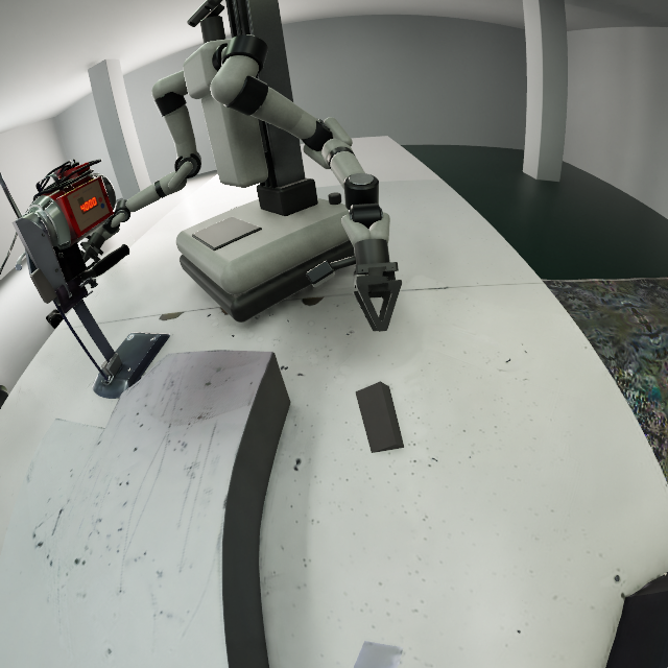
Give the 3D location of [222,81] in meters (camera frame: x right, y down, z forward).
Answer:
(-0.221, -0.502, 0.485)

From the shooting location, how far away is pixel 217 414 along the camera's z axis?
1.493 ft

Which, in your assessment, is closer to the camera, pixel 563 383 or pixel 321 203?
pixel 563 383

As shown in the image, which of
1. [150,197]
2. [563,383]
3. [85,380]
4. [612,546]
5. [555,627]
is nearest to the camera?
[555,627]

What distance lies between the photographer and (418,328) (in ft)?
2.51

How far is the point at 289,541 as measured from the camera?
42.8cm

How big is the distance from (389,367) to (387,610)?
1.537 ft

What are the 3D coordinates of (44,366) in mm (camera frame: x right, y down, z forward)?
(-1027, 117, 827)

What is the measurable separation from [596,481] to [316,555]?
19.50 inches

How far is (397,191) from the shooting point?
160.3 centimetres

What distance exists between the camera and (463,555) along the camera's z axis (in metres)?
0.38

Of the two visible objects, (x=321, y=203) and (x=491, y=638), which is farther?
(x=321, y=203)

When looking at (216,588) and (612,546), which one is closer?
(216,588)

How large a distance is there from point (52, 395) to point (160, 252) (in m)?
0.89

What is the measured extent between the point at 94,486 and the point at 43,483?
0.14 m

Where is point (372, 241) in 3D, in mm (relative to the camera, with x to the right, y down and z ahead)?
(60, -146, 497)

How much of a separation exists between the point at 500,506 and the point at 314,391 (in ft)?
1.36

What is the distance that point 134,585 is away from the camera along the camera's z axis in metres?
0.26

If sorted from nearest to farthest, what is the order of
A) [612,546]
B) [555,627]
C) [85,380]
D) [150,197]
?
[555,627]
[612,546]
[85,380]
[150,197]

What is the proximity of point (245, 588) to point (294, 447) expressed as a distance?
0.27 m

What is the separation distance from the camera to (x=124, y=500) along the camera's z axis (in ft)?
1.14

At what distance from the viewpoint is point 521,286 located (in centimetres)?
85.0

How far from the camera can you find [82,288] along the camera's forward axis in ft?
1.98
